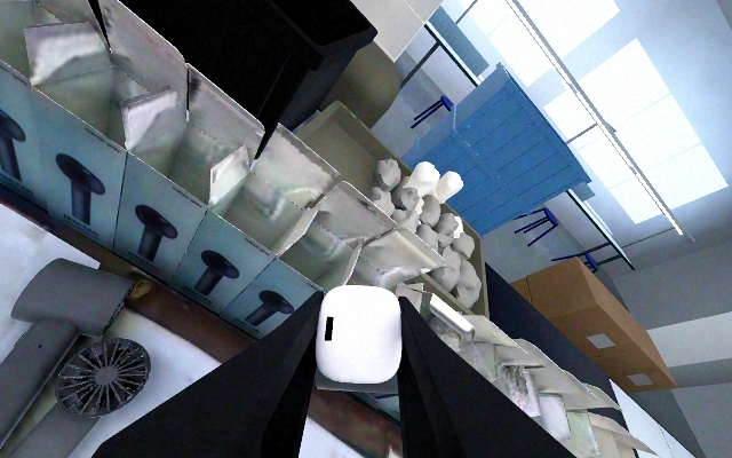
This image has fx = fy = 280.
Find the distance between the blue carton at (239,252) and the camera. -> Around 26.5 cm.
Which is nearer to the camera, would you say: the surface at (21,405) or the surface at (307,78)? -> The surface at (21,405).
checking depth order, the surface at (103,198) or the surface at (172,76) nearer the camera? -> The surface at (172,76).
